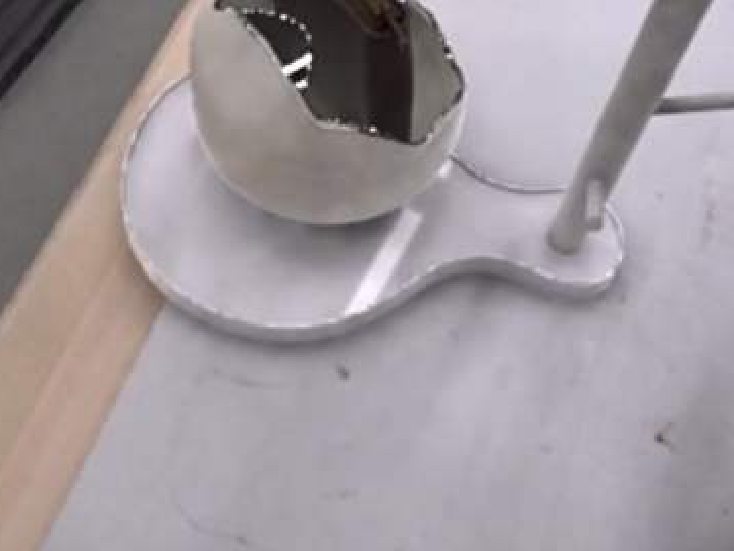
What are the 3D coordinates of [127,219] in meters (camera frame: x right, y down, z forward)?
(-0.118, -0.028, 0.553)

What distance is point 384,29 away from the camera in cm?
48.8

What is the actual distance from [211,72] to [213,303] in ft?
0.364

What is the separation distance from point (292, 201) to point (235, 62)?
2.62 inches

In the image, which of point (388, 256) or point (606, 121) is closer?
point (606, 121)

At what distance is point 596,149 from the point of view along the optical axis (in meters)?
0.490

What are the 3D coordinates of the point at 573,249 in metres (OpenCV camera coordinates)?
(0.104, -0.013, 0.564)

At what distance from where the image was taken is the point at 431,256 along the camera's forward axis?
22.10 inches

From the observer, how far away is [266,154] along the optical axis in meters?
0.490

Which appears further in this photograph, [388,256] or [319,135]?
[388,256]

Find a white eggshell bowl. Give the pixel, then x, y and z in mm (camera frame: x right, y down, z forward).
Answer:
(227,96), at (-62, -79, 497)

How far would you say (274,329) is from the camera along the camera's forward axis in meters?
0.535

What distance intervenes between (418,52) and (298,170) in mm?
127

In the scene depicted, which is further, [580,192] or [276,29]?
[580,192]

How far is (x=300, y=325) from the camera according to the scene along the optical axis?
0.534 metres

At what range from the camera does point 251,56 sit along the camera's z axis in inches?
19.13

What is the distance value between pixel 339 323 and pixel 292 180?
0.081 metres

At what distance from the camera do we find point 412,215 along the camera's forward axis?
1.875ft

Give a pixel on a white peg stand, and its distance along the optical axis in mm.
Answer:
(247, 243), 556 mm
